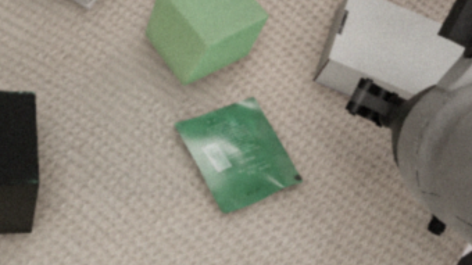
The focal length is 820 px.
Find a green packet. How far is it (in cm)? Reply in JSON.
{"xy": [224, 151], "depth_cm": 73.2}
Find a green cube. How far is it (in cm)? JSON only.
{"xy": [190, 18], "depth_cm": 71.3}
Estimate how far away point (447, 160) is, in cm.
39.0
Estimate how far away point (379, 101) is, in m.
0.56
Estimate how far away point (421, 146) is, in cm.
43.9
